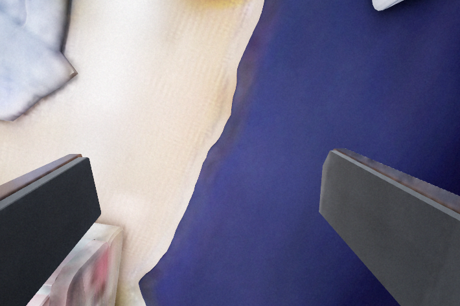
Input: Which way is the spot at x=297, y=305 from the fingertips, left or right, and how far? Give it in cm. Tell me briefly.
Output: 7.6 cm to the right, more or less.
Input: In the wrist image, what vertical offset does the spot at x=297, y=305 have from the end effector's pointing axis? Give it in cm. Answer in a sentence.
Output: Nudge it 14.9 cm down.
Input: If the gripper moves 2 cm in the direction it points, is it still short of the spot at x=297, y=305, or not?
Output: Yes
